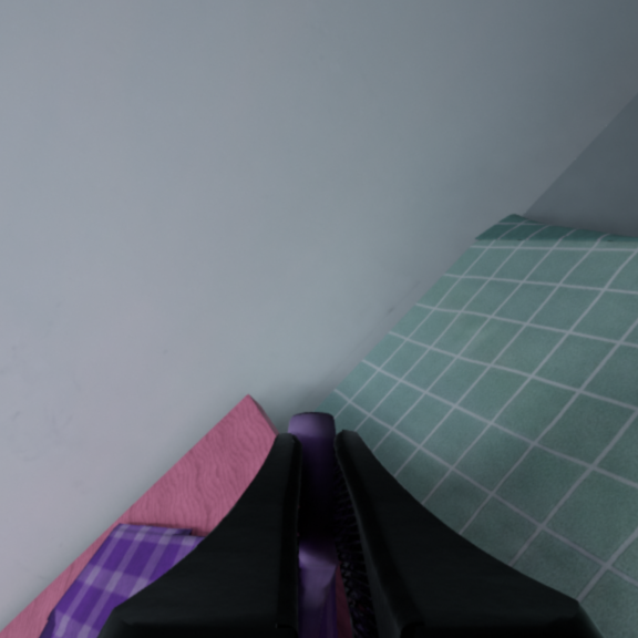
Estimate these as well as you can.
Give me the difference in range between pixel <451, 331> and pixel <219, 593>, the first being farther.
Approx. 428 mm
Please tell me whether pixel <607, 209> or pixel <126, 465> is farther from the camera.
Pixel <607, 209>
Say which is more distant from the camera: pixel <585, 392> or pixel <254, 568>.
Pixel <585, 392>
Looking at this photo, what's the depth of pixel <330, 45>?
Approx. 479 mm
